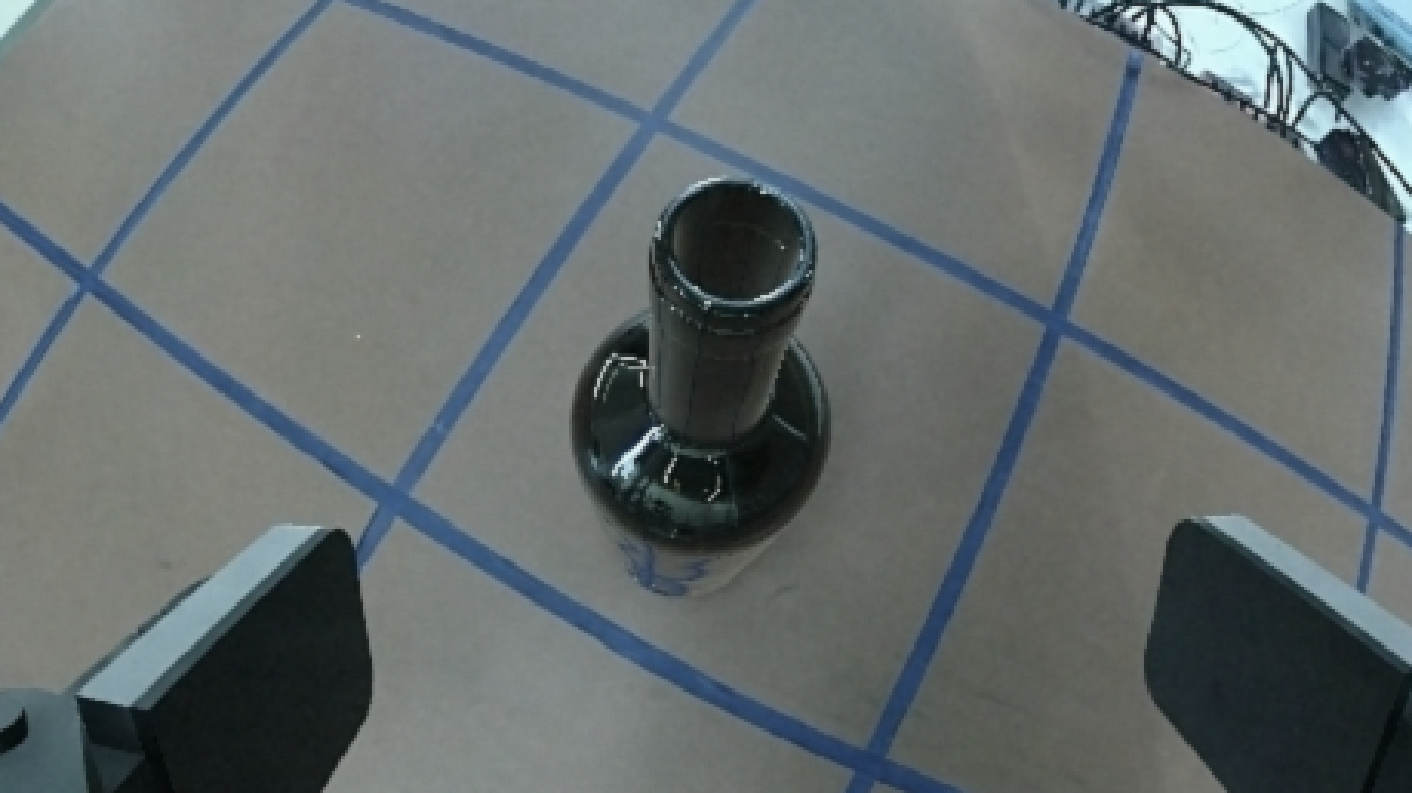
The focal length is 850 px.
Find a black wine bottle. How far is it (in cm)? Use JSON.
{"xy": [739, 404], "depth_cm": 17.5}
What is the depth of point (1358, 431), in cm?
40.9
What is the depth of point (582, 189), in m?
0.43
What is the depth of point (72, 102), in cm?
44.3
